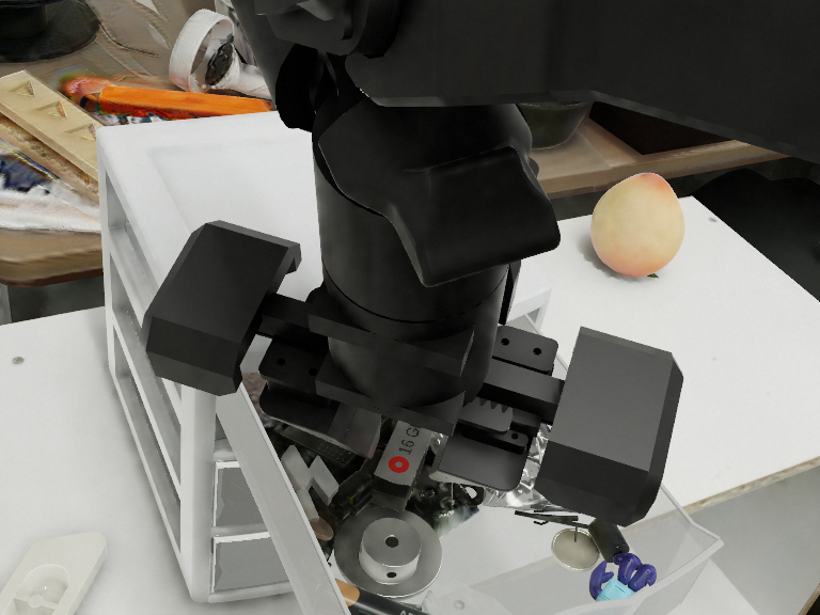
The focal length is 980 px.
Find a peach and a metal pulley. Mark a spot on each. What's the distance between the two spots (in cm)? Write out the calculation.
Peach: at (633, 211), depth ≈ 76.2 cm
Metal pulley: at (399, 551), depth ≈ 39.6 cm
Gap across the image ≈ 24.7 cm
Depth gap = 76.2 - 39.6 = 36.6 cm
Straight-line distance = √(gap across the image² + depth gap²) = √(24.7² + 36.6²) = 44.2 cm
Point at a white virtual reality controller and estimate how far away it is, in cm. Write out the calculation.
Pixel: (210, 75)
Edges: (219, 89), (226, 16)
Span in the image = √((226 - 219)² + (89 - 16)²) = 73 px
Real span ≈ 7.7 cm
Distance = focal length × real span / span in the image = 980 × 7.7 / 73 = 103.4 cm
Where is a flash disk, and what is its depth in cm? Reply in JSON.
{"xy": [390, 475], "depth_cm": 42.7}
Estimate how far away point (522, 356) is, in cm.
35.2
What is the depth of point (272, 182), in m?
0.518
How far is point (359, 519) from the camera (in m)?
0.419
